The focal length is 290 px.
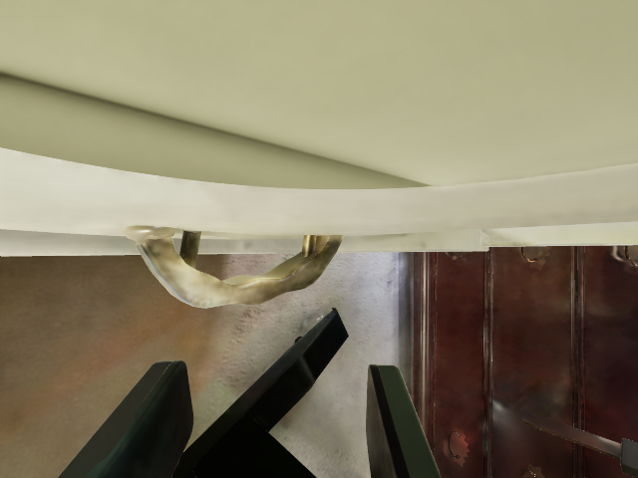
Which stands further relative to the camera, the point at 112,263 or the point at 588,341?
the point at 588,341

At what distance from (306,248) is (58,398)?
583 millimetres

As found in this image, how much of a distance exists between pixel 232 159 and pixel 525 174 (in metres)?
0.148

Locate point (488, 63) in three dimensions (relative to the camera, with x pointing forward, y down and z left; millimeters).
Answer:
(62, -37, -36)

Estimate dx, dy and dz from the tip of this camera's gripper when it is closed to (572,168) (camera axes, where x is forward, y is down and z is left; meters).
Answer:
(0.066, -0.073, -0.133)

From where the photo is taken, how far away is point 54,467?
43.1cm

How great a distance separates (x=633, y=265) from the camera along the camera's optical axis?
559 mm

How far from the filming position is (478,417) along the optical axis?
76.8cm

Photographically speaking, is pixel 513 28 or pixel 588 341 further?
pixel 588 341

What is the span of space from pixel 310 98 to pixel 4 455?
633mm

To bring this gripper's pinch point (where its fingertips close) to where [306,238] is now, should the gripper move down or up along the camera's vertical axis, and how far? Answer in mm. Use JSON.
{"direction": "up", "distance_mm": 39}

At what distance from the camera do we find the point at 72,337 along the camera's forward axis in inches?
17.64

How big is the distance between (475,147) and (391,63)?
6.8cm

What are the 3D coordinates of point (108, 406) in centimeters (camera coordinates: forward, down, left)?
(47.4, 27.4, 34.3)

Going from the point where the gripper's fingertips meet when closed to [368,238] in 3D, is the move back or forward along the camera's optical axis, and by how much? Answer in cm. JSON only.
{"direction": "forward", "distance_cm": 6.6}

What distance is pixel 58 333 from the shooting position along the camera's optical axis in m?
0.438

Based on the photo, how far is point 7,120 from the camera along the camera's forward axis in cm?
6.4

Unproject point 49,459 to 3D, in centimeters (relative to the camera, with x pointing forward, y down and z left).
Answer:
(42.8, 32.5, 39.6)

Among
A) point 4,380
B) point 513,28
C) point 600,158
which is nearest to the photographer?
point 513,28

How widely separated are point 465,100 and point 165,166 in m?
0.084

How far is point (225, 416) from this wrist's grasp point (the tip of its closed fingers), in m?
0.516

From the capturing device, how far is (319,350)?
0.602m

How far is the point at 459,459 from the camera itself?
2.636ft

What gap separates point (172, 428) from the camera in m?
0.065

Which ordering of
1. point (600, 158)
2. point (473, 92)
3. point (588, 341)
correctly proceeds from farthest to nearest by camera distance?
point (588, 341) → point (600, 158) → point (473, 92)

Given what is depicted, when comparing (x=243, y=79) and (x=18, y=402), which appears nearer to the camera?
(x=243, y=79)

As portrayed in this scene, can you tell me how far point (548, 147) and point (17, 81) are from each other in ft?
0.536
